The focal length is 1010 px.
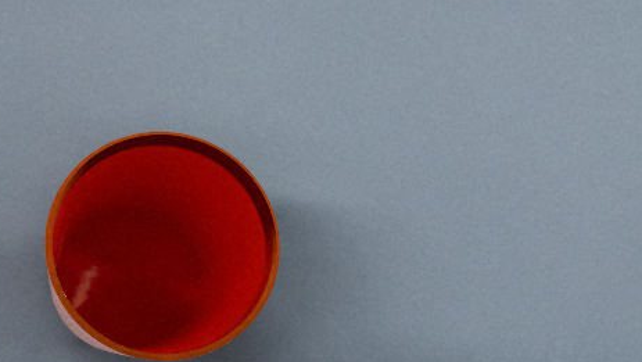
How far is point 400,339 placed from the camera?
402mm

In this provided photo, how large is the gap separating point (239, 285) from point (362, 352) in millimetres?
82

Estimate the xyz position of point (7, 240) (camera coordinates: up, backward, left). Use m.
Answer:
(-0.021, -0.363, 0.109)

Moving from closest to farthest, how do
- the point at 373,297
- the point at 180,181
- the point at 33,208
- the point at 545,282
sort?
1. the point at 180,181
2. the point at 33,208
3. the point at 373,297
4. the point at 545,282

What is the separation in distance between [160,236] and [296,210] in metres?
0.055

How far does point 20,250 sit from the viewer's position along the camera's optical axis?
364 millimetres

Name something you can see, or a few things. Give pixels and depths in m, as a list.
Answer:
- orange cup (175, 248): 0.378 m

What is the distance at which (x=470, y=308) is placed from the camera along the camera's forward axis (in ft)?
1.361

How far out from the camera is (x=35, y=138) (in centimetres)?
37.4

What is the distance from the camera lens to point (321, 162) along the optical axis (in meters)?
0.408

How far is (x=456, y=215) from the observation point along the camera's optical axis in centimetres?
42.3

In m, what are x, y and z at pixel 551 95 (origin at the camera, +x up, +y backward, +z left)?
(0.039, -0.452, -0.104)

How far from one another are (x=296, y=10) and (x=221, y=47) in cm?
3.7

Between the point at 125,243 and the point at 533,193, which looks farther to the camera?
the point at 533,193

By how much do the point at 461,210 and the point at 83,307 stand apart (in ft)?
0.519

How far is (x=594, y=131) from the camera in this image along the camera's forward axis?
17.92 inches

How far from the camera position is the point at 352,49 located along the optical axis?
1.391ft

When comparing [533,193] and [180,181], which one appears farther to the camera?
[533,193]
